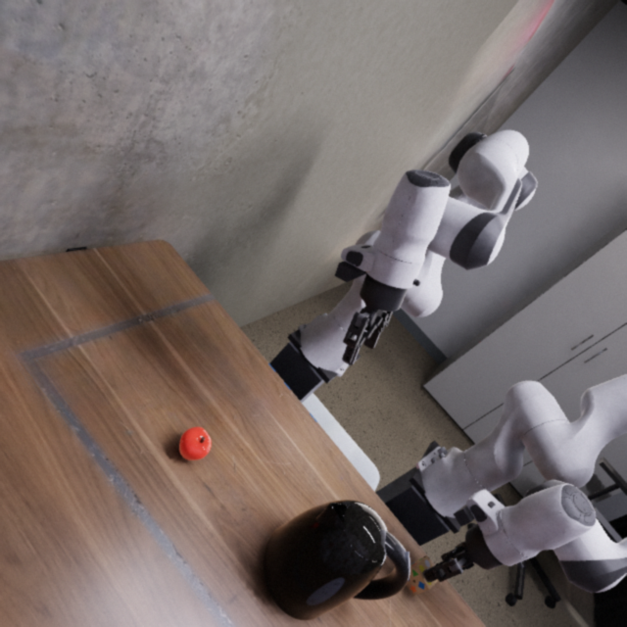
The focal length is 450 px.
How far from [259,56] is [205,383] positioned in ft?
2.322

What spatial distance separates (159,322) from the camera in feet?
3.329

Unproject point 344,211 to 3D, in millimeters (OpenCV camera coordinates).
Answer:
(148, -491, 2140)

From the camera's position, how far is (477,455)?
1087 millimetres

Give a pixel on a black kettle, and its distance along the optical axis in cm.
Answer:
(350, 549), 69.0 cm

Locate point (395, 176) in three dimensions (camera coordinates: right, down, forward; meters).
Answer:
(0.415, -0.694, 2.266)

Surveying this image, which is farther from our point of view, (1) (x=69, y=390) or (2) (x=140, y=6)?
(1) (x=69, y=390)

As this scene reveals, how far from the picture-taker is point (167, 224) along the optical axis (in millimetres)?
1201

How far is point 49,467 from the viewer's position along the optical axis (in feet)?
2.276

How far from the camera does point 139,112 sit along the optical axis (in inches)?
33.16

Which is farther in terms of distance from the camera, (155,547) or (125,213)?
(125,213)

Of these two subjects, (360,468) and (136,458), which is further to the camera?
(360,468)

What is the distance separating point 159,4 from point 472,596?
2639 mm

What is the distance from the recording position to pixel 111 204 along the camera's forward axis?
98.8 centimetres

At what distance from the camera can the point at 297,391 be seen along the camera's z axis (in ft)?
4.192

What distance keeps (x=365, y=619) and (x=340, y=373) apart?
0.586 meters

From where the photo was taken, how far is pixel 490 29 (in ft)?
5.393

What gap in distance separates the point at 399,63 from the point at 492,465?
118.5 cm
